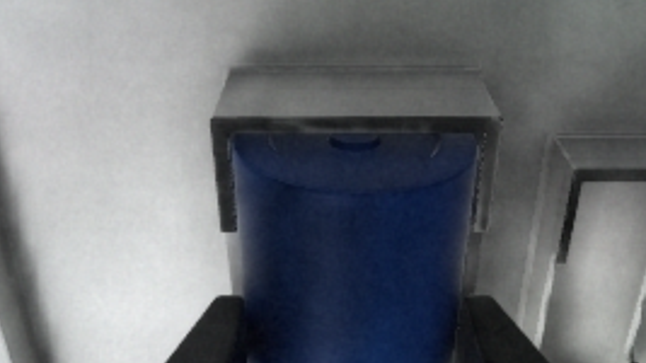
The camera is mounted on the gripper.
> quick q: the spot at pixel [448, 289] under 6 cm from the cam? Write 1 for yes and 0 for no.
0
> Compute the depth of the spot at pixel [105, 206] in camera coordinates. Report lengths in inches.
Approximately 4.9 in
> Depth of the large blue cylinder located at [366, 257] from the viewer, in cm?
Approximately 8.7 cm
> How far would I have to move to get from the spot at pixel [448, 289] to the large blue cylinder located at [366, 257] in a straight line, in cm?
Approximately 1.6 cm
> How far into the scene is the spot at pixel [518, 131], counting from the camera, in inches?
Approximately 4.6 in
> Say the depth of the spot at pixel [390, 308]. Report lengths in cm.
Approximately 9.1 cm
